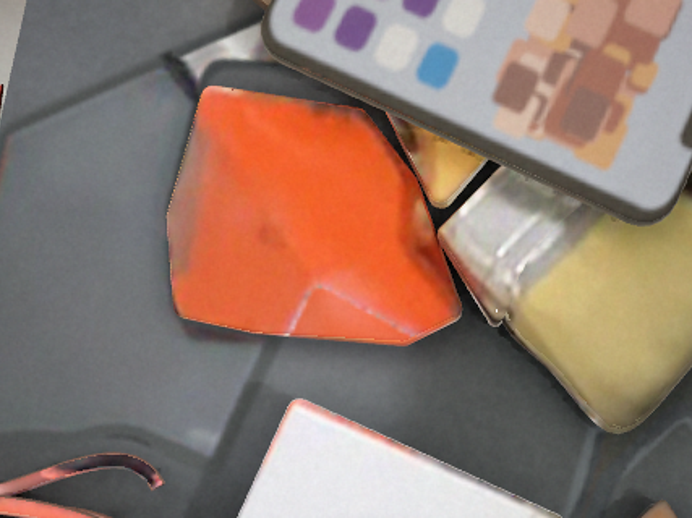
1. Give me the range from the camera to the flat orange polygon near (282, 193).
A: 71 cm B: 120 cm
A
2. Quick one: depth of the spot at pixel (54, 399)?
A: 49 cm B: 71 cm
B
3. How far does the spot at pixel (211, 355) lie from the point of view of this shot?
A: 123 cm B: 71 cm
B
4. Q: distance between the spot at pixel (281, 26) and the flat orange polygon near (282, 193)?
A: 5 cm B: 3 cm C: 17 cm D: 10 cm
A
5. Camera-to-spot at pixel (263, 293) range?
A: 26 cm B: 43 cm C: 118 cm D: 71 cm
D
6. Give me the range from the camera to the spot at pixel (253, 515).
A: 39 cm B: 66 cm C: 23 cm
B
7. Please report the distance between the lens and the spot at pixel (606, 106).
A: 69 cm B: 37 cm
A
